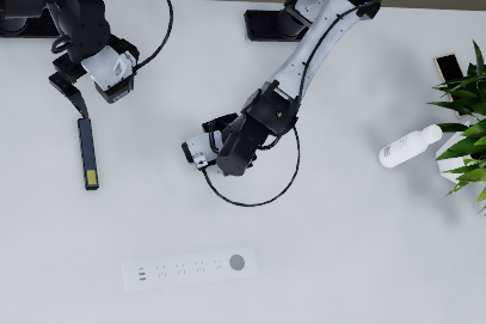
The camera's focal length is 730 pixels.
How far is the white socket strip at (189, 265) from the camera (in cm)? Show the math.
Physical span ~ 5.9 cm
Edge pixels: (188, 253), (191, 283)
Apparent span = sqrt((191 - 188)**2 + (283 - 253)**2) = 30 px
Distance = focal length * physical span / apparent span = 730 * 5.9 / 30 = 143.6 cm
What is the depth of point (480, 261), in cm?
171.8
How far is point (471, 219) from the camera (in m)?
1.736
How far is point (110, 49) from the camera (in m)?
1.094
